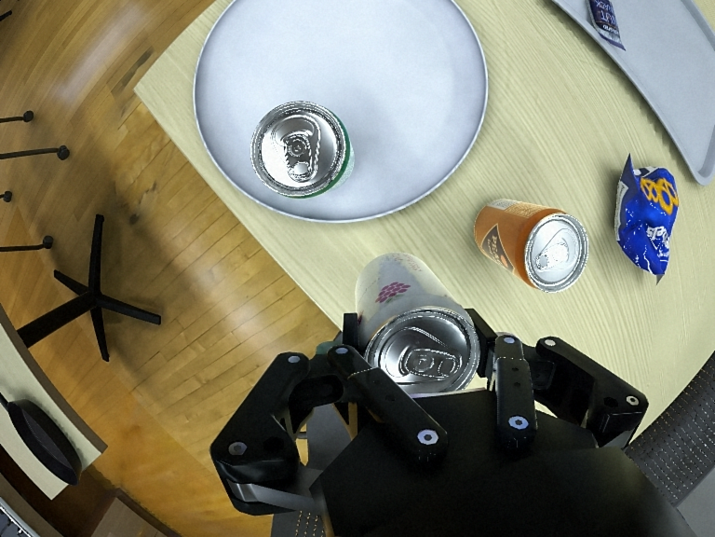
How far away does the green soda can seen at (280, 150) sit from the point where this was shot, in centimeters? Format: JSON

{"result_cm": 16.5}

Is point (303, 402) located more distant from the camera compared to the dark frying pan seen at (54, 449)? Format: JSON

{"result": false}

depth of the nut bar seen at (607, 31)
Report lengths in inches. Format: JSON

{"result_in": 7.7}

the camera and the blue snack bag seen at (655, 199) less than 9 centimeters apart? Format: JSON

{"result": false}

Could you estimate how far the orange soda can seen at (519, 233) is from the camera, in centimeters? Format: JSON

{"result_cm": 18.7}

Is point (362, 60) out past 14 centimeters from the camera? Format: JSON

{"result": true}

